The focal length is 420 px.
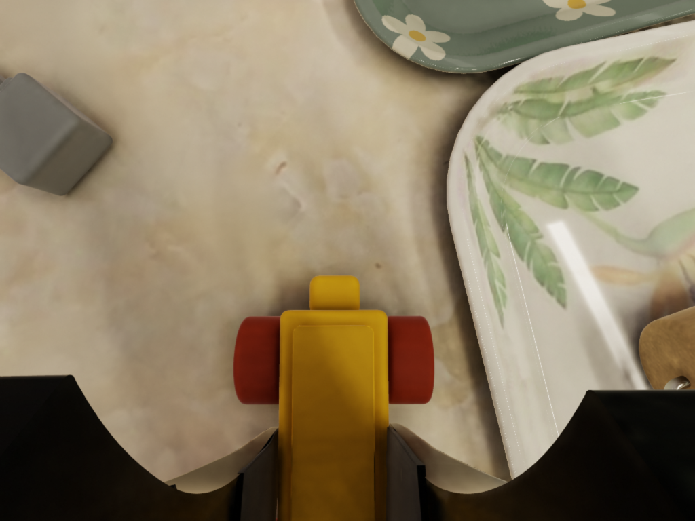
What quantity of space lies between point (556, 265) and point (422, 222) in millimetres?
53

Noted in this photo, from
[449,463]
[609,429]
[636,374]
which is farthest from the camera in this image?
[636,374]

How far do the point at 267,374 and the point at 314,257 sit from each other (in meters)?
0.055

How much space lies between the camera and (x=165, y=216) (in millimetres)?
166

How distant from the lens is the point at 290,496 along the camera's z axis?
116 millimetres

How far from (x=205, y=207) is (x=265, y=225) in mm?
25

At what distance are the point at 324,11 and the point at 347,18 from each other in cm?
1.0

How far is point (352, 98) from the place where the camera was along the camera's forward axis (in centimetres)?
17.0

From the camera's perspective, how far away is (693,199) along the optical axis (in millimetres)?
163

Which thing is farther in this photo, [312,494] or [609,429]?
[312,494]

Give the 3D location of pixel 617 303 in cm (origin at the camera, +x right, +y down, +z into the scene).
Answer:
(10.2, 1.6, 16.0)

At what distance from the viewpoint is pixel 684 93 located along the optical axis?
6.52 inches

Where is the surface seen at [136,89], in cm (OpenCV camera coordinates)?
(-8.5, -6.9, 17.0)

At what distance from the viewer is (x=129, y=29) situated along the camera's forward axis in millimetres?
172

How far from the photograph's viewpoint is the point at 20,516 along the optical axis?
0.087 feet

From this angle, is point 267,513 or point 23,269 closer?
point 267,513

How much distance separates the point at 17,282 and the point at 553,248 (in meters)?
0.207

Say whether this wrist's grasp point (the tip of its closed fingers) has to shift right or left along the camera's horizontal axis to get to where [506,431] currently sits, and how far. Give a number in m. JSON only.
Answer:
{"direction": "right", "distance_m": 0.057}

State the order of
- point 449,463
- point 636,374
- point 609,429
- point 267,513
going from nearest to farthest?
1. point 609,429
2. point 449,463
3. point 267,513
4. point 636,374

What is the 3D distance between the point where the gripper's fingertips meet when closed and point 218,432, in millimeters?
54

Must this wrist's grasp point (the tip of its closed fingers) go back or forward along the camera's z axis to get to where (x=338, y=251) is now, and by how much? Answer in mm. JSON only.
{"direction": "forward", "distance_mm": 34}

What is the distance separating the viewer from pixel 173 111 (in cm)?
16.9

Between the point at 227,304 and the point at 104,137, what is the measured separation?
78 mm

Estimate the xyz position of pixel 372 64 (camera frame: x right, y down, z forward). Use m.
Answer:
(0.010, -0.080, 0.172)

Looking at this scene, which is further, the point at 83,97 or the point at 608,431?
the point at 83,97

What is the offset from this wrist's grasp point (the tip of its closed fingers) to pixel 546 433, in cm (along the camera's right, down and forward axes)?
(7.6, 1.3, 2.2)

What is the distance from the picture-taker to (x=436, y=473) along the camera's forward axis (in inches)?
3.09
